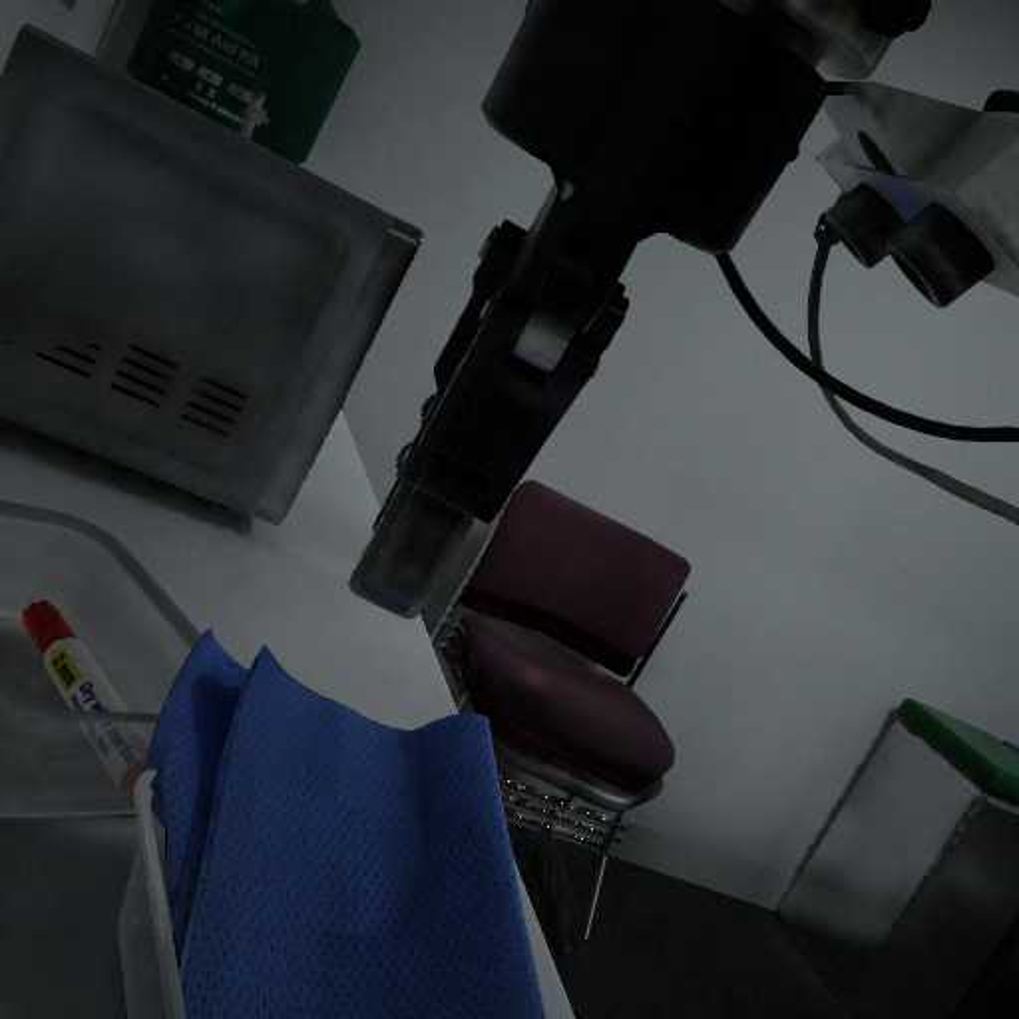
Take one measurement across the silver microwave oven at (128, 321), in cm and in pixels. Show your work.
Real size ≈ 24.1 cm
Endpoints: (68, 443), (226, 127)
Apparent size = √((226 - 68)² + (443 - 127)²) = 353 px
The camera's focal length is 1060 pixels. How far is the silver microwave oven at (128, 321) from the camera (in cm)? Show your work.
Depth = focal length × real size / apparent size = 1060 × 24.1 / 353 = 72.4 cm
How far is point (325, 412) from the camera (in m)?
0.774
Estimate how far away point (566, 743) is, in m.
2.004
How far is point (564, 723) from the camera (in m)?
2.068
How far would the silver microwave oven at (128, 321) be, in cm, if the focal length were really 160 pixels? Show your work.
Depth = focal length × real size / apparent size = 160 × 24.1 / 353 = 10.9 cm
